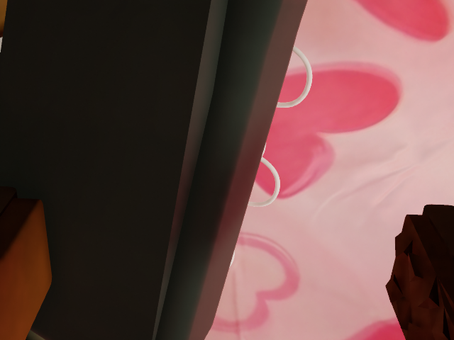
> I need to line up with the white pot rack seen at <296, 102>. How far sideways? Answer in mm. Answer in JSON. Positive means right.
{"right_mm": 55}
> Report the distance the white pot rack seen at <296, 102> lies ahead of the fingertips along the gripper's heading. Answer in mm. Answer in JSON.
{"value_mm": 372}
